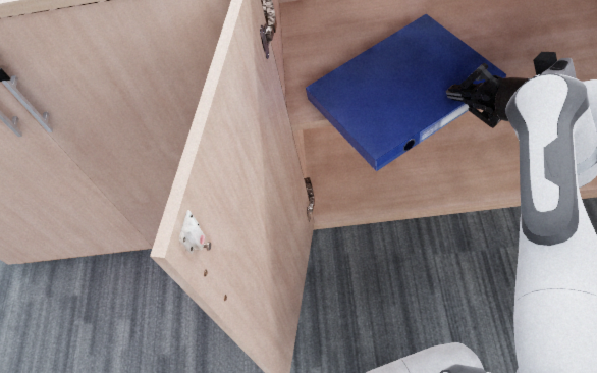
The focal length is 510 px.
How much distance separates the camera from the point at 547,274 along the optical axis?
0.584 metres

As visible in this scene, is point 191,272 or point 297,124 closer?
point 191,272

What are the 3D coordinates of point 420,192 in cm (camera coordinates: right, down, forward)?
(33.9, 1.6, 143.2)

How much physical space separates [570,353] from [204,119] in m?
0.467

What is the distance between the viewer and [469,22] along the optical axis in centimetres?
114.7

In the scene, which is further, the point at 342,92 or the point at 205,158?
the point at 342,92

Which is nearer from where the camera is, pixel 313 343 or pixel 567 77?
pixel 567 77

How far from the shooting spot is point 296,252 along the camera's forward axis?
47.52 inches

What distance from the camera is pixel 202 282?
62.2cm

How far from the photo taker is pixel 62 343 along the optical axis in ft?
4.577

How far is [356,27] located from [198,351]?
90.5cm

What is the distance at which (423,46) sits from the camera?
1077mm

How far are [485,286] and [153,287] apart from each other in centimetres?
90.2

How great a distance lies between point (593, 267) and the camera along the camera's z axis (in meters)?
0.573

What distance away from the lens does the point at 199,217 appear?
1.961 ft

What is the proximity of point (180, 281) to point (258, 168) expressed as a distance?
0.294m

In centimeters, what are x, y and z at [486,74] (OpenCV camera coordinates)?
(32.2, -19.1, 88.4)

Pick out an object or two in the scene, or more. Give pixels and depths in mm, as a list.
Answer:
- blue folder [389,85]: 1036 mm
- cabinet door [240,249]: 768 mm
